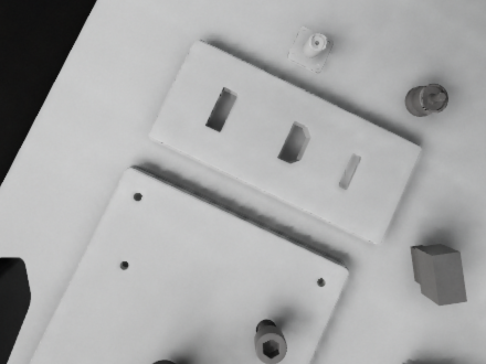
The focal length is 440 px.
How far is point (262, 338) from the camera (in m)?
0.178
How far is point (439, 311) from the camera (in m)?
0.211
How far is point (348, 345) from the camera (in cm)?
20.7
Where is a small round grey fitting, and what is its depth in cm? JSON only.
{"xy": [419, 104], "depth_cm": 20.2}
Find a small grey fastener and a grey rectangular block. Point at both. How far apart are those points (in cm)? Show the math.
Small grey fastener: pixel (276, 351), depth ≈ 18.1 cm
Grey rectangular block: pixel (442, 265), depth ≈ 18.5 cm
Offset across the image ≈ 7.7 cm
Depth offset = 18.5 - 18.1 = 0.4 cm
Distance = sqrt(offset across the image^2 + depth offset^2) = sqrt(7.7^2 + 0.4^2) = 7.7 cm
